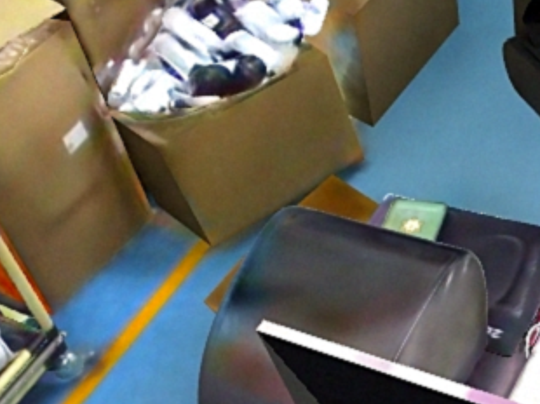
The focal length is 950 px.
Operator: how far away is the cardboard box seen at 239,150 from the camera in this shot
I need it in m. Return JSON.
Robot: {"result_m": 2.273}
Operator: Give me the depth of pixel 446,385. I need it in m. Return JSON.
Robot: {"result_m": 0.555}
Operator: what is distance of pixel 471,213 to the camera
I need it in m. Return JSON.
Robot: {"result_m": 1.220}
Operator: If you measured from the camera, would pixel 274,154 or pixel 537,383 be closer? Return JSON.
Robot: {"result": "pixel 537,383"}
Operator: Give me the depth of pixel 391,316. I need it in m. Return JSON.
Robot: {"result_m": 0.872}
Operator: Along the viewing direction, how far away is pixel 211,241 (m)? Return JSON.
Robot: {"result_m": 2.367}
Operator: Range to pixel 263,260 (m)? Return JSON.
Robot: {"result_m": 0.966}
